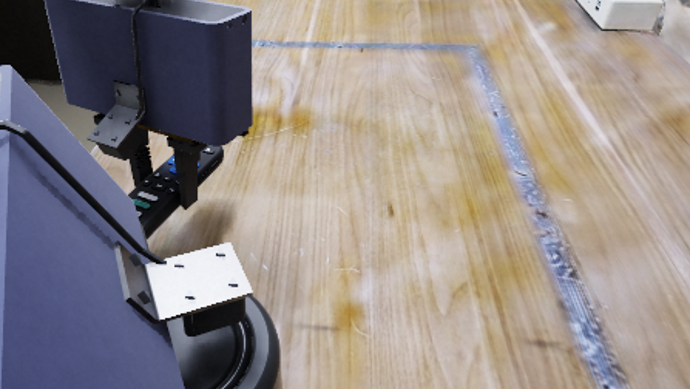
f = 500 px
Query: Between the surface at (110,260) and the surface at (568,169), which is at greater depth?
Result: surface at (568,169)
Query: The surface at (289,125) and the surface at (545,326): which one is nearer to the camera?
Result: surface at (545,326)
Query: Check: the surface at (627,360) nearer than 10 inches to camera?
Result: Nope.
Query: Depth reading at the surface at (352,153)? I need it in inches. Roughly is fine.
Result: 21
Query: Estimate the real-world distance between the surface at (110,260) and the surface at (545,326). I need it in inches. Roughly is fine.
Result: 13
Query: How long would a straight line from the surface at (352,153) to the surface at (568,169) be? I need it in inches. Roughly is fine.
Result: 9
